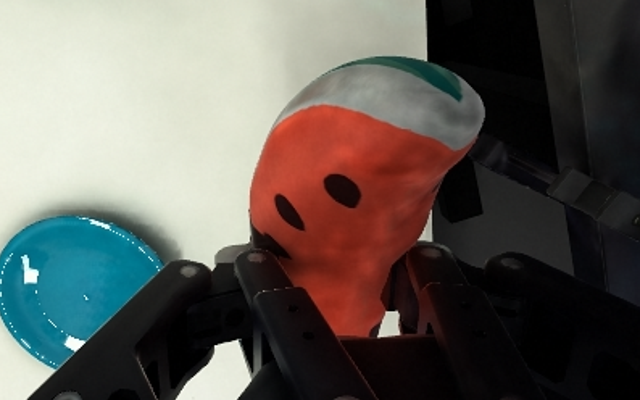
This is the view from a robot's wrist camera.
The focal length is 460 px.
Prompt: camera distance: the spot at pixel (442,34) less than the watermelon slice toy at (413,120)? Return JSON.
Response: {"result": false}

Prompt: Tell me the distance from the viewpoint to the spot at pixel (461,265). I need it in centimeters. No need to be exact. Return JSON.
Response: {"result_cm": 14}

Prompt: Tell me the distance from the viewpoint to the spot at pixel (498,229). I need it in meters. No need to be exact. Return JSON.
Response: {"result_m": 1.21}

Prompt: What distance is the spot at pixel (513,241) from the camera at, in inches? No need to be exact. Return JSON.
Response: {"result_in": 48}

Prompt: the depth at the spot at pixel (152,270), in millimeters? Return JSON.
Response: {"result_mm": 218}

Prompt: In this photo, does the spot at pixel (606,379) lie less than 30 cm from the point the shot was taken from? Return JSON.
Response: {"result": true}

